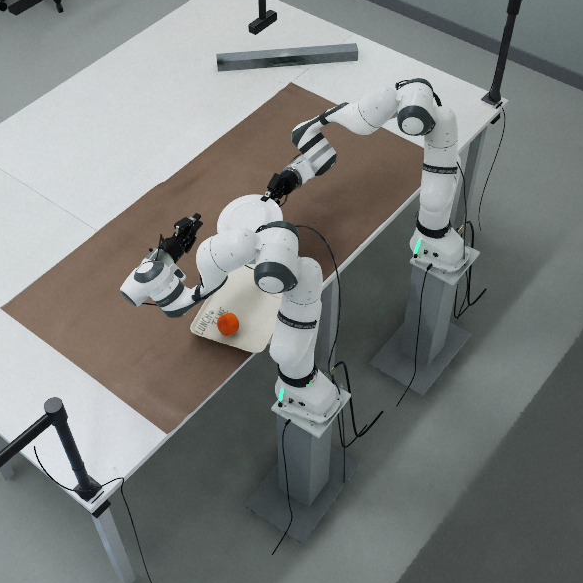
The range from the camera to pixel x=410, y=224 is 13.9 feet.
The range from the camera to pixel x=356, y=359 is 12.2 feet.
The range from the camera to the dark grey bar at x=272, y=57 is 12.4 feet.
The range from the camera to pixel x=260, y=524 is 10.7 feet.
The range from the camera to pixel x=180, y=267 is 10.1 feet.
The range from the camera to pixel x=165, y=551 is 10.4 feet.
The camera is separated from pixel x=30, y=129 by 11.6 feet.
